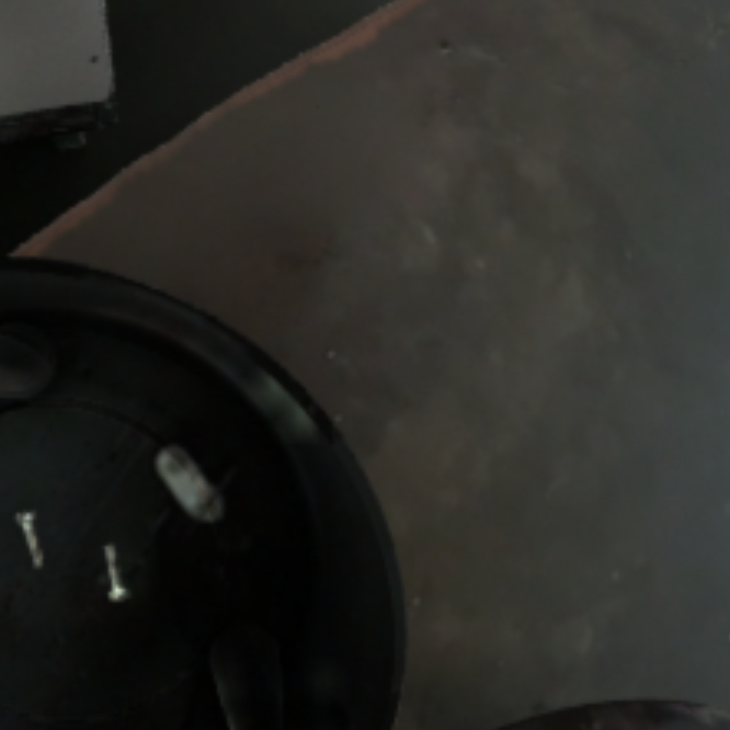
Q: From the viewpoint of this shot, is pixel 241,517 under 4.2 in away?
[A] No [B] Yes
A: A
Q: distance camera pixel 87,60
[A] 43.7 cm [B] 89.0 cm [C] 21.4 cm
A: B
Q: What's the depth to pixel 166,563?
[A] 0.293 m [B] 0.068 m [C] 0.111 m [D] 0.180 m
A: D
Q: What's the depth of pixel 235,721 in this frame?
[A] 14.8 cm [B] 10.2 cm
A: A
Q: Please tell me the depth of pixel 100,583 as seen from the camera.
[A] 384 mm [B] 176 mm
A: B
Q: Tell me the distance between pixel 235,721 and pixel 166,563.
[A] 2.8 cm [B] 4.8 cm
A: B
